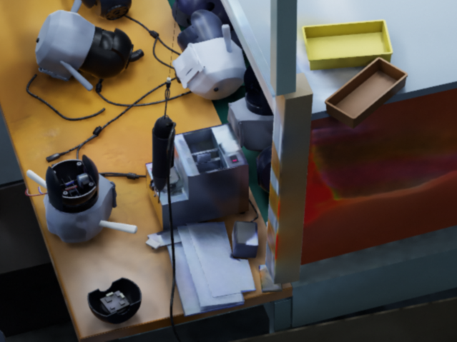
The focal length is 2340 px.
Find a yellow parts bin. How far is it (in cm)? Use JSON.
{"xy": [334, 44], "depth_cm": 441.8}
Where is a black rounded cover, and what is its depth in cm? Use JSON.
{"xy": [125, 290], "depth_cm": 452.3}
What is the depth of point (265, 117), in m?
4.71
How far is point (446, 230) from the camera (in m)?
4.68
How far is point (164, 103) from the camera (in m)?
4.94
